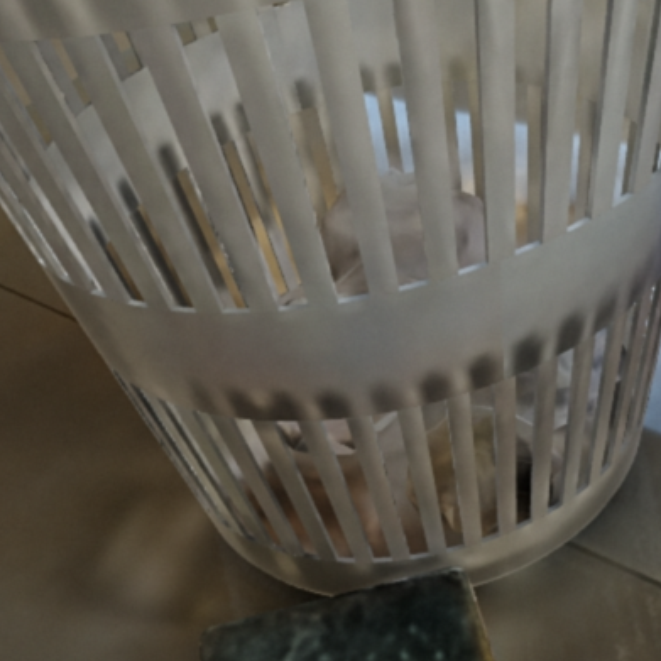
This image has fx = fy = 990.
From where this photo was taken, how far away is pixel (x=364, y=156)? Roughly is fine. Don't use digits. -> twenty-two centimetres
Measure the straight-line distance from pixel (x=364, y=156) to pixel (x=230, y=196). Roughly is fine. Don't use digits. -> three centimetres
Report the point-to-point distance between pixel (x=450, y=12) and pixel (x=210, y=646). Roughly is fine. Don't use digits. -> twenty-eight centimetres
